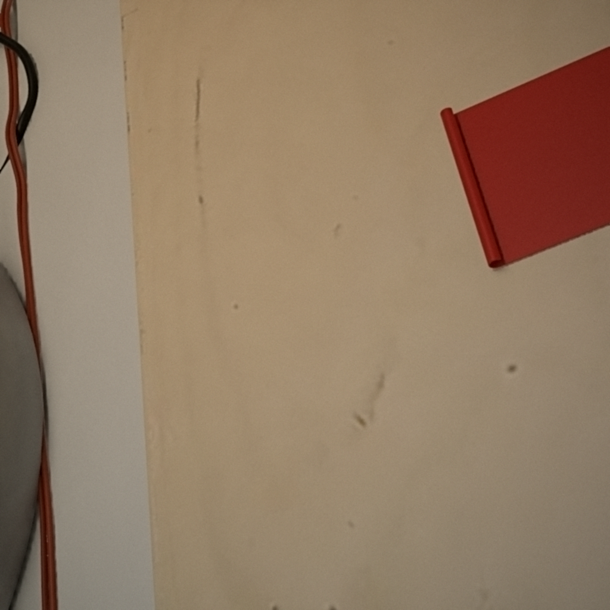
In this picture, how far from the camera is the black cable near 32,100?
42.3 centimetres

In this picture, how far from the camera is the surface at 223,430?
30.2 centimetres

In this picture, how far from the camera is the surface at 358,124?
32.7 centimetres

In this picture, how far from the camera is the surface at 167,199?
35.1 centimetres

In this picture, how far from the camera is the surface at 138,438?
33.1 centimetres

